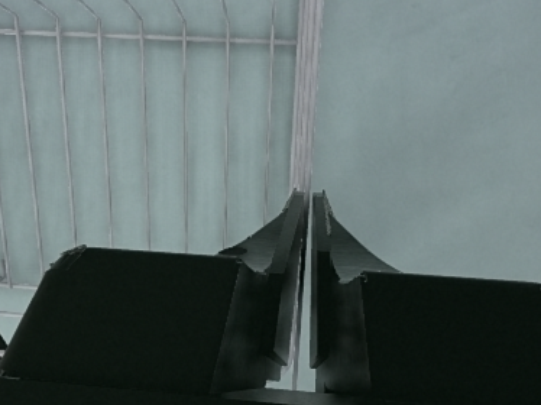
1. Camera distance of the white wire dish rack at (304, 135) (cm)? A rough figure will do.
roughly 15 cm
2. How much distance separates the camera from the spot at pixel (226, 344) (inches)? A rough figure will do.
roughly 1 in
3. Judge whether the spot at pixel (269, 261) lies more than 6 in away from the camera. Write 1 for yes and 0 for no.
0
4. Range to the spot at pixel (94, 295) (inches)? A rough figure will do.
roughly 1 in
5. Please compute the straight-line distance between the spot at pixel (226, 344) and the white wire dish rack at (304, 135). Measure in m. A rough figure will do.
roughly 0.13 m
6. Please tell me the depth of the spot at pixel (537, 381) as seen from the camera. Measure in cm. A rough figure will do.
roughly 2 cm
